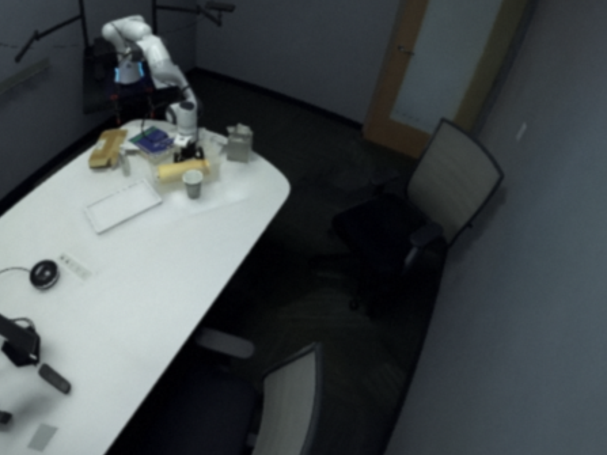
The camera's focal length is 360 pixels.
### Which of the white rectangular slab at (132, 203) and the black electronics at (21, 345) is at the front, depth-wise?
the black electronics

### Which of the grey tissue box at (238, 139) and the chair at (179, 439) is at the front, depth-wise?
the chair

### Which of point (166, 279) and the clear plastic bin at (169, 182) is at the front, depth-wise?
point (166, 279)

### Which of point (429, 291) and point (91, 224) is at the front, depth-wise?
point (91, 224)

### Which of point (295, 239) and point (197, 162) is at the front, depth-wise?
point (197, 162)

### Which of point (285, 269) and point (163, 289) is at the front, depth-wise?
point (163, 289)

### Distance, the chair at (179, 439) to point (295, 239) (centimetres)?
around 156 centimetres

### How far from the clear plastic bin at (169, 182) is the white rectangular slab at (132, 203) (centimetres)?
around 19 centimetres

